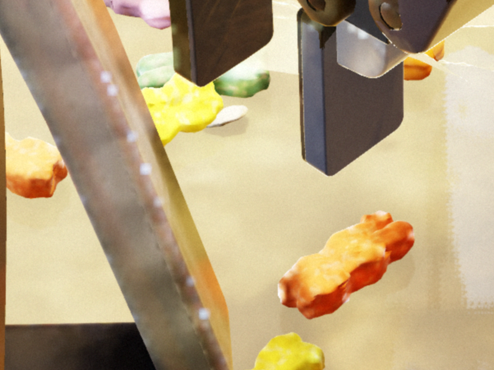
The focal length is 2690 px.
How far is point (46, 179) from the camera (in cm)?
57.0
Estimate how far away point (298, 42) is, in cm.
48.7
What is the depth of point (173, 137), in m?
0.580
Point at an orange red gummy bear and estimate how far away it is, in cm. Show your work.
Location: (355, 252)
Edge pixels: (286, 306), (407, 222)
Span in pixels = sqrt((407 - 286)^2 + (306 - 222)^2) = 147 px
Physical span: about 3.1 cm
Depth = focal length * physical span / span in pixels = 2690 * 3.1 / 147 = 56.7 cm
